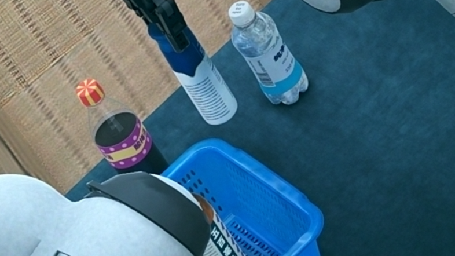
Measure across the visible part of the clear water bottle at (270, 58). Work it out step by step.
Actual size ≈ 5.4 cm
Edges: (252, 70), (287, 48)
Apparent size = √((287 − 252)² + (70 − 48)²) = 41 px
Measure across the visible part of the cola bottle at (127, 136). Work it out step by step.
Actual size ≈ 6.3 cm
Edges: (102, 154), (143, 125)
Apparent size = √((143 − 102)² + (154 − 125)²) = 50 px
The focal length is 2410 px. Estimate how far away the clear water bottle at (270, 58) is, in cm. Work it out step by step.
Distance from the camera = focal length × actual size / apparent size = 2410 × 5.4 / 41 = 317.4 cm
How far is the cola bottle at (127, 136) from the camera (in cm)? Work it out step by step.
Distance from the camera = focal length × actual size / apparent size = 2410 × 6.3 / 50 = 303.7 cm
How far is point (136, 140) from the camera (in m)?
3.050
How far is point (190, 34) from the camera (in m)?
3.034
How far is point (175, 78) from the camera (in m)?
4.003
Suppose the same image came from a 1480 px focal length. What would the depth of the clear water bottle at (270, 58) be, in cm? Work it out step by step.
Distance from the camera = focal length × actual size / apparent size = 1480 × 5.4 / 41 = 194.9 cm
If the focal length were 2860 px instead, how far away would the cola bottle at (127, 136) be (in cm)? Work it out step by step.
Distance from the camera = focal length × actual size / apparent size = 2860 × 6.3 / 50 = 360.4 cm
